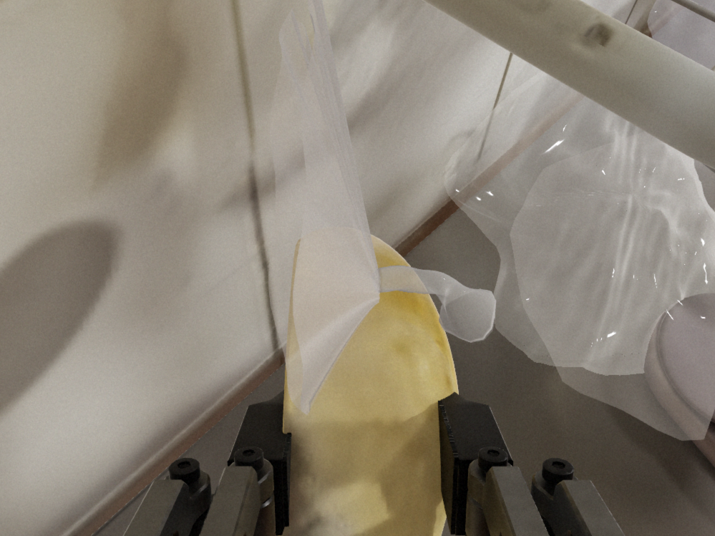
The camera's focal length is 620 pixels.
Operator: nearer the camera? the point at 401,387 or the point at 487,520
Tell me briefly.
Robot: The point at 487,520, I think.
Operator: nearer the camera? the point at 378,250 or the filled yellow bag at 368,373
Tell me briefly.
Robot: The filled yellow bag at 368,373, I think.
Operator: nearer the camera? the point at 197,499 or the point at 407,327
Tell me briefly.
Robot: The point at 197,499, I think.
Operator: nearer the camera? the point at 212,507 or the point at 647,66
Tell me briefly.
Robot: The point at 212,507, I think.
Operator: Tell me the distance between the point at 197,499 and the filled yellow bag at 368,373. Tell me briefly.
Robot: ~5.3 cm
